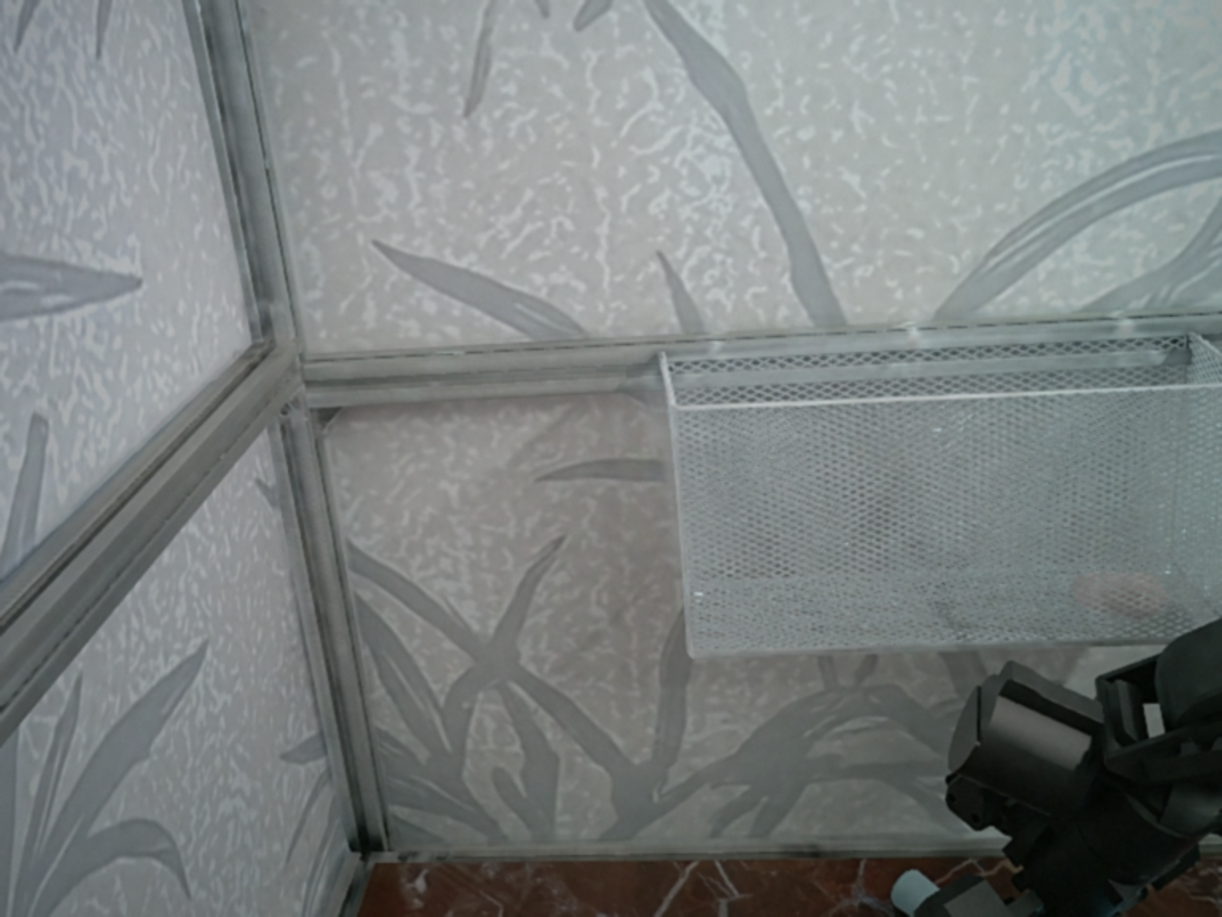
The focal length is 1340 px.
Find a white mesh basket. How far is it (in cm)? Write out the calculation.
Position in the image: (696, 626)
Edge pixels: (939, 350), (950, 650)
Size in the image = sqrt((950 - 939)^2 + (650 - 350)^2) = 300 px
Physical size ≈ 19.2 cm
Distance = focal length * physical size / size in the image = 1340 * 19.2 / 300 = 85.8 cm
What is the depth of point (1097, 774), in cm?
68.3
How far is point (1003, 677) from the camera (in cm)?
69.7
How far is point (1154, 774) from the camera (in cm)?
64.9
